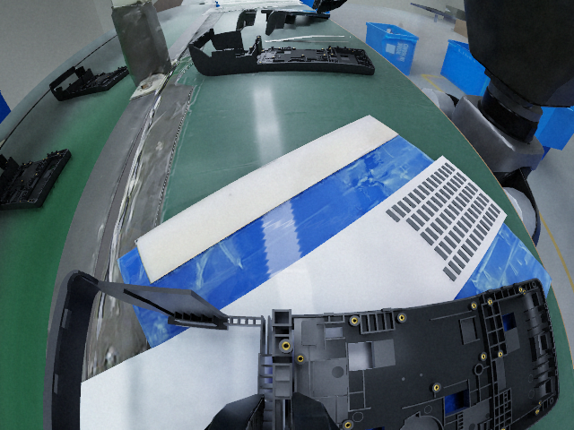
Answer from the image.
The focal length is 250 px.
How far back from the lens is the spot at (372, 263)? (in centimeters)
11.4 centimeters
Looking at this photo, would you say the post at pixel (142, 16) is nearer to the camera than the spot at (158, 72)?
yes
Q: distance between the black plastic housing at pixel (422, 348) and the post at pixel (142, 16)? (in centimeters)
37.9 centimeters
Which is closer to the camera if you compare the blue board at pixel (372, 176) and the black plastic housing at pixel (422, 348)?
the black plastic housing
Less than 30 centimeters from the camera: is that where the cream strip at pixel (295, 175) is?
yes
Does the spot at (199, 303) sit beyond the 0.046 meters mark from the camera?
yes
